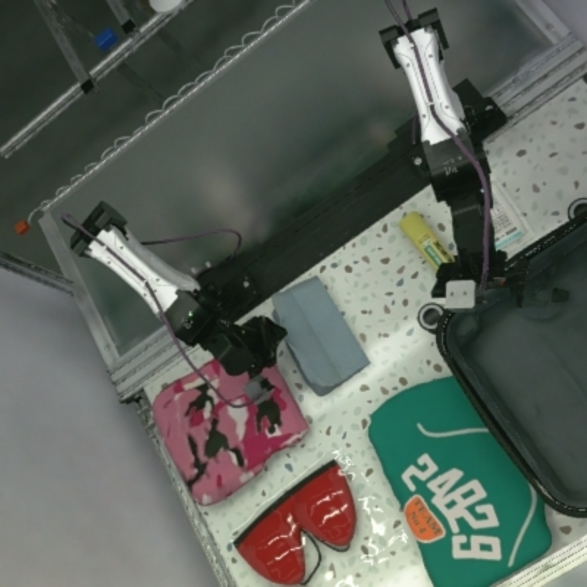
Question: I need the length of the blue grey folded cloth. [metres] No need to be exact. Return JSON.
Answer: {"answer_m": 0.2}

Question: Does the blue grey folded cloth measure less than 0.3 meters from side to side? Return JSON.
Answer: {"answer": true}

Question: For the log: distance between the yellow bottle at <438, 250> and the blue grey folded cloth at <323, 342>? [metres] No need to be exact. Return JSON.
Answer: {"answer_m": 0.3}

